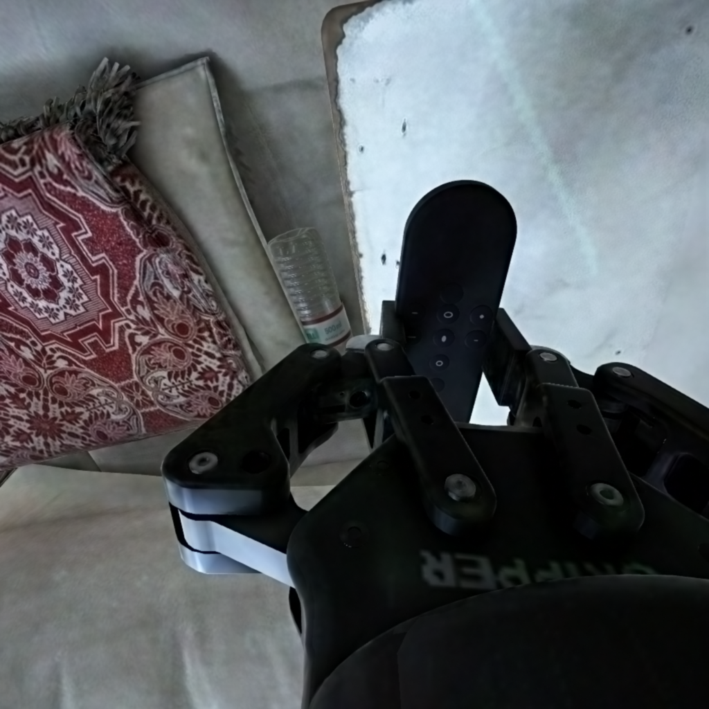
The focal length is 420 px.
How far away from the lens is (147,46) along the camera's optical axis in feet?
1.26

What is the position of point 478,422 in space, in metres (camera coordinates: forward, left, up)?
(0.282, -0.084, -0.046)

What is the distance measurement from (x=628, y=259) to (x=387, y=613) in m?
0.23

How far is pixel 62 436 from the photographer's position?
1.702 feet

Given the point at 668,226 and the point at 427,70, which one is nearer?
the point at 427,70

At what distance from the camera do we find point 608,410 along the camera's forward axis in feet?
0.39

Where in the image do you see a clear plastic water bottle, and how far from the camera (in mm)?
(325, 327), 501 mm

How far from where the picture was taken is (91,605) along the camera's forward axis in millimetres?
410

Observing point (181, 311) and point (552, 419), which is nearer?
point (552, 419)

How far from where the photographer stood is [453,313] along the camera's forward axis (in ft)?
0.49

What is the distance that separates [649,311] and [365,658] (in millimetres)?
262

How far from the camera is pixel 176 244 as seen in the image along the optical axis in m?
0.41

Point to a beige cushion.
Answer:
(186, 157)

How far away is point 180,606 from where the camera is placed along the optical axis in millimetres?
394

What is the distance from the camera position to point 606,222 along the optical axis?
212mm

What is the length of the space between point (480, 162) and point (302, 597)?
19.8cm

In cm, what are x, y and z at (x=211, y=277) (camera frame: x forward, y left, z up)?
(44.1, 15.2, 8.1)

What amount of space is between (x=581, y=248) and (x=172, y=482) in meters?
0.22

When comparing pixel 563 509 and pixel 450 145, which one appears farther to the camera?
pixel 450 145
